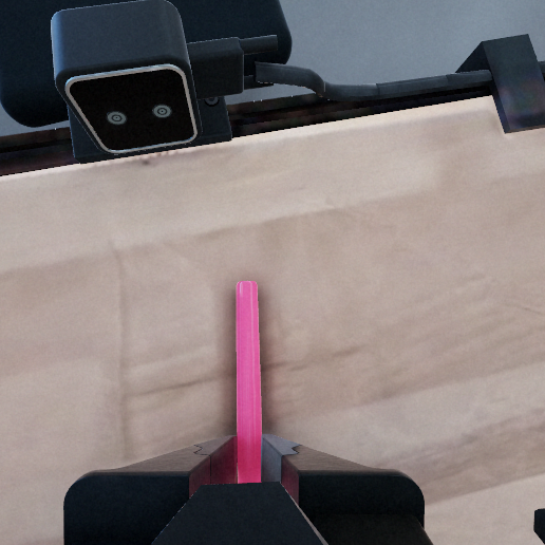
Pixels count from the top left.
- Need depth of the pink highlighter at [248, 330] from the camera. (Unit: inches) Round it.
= 6
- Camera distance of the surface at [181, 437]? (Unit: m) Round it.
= 0.14
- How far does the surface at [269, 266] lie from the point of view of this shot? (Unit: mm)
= 160
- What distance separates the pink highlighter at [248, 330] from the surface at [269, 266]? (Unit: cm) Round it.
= 3
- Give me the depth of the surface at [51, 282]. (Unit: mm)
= 148
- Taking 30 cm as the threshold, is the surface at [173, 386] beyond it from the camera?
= No
